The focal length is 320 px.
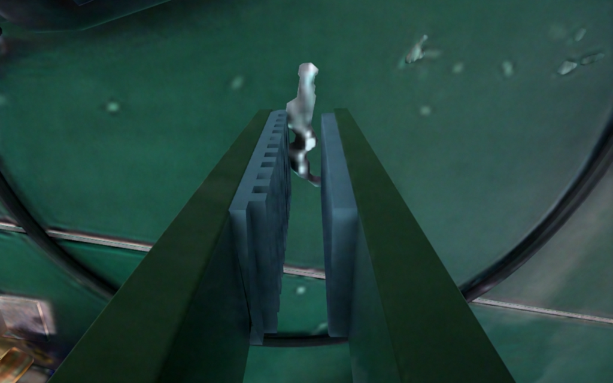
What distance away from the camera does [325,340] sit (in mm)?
196

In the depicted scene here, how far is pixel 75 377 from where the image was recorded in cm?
2.0

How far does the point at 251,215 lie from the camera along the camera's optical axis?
0.129 ft

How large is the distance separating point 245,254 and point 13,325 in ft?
0.824

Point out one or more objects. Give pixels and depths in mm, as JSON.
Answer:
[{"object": "black cord", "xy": [524, 256], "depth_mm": 161}]

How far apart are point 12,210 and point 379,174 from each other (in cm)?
18.3

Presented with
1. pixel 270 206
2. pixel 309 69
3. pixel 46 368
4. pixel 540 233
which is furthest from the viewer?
pixel 46 368

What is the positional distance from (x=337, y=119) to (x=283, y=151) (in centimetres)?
1.4

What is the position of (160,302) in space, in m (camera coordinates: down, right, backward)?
(0.009, -0.011, -0.025)

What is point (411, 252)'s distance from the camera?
0.029 m

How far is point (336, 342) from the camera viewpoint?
195mm

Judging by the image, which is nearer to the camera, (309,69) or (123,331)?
(123,331)

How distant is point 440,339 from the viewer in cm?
2.1

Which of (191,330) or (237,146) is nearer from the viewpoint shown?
(191,330)

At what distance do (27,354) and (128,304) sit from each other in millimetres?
239

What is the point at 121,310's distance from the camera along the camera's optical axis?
24 millimetres

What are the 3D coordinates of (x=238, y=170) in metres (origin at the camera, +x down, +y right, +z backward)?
(-0.003, -0.010, -0.046)

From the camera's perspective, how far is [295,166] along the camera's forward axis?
0.264ft
